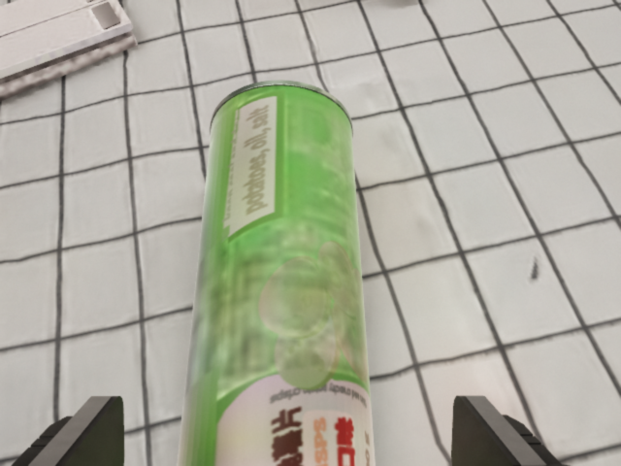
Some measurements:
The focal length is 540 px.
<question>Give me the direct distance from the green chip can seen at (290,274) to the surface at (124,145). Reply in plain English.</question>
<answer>A string stretched from the green chip can seen at (290,274) to the surface at (124,145) would measure 161 mm.</answer>
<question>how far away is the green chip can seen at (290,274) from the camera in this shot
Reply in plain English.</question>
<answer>The range from the camera to the green chip can seen at (290,274) is 182 mm.</answer>
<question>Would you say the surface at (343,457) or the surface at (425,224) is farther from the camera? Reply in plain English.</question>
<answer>Comparing the surface at (425,224) and the surface at (343,457), the more distant object is the surface at (425,224).</answer>
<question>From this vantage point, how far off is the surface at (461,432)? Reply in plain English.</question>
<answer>The distance between the lens and the surface at (461,432) is 135 mm.</answer>
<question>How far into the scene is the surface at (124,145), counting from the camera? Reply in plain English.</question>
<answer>Along the camera's viewing axis, the surface at (124,145) is 296 mm out.</answer>
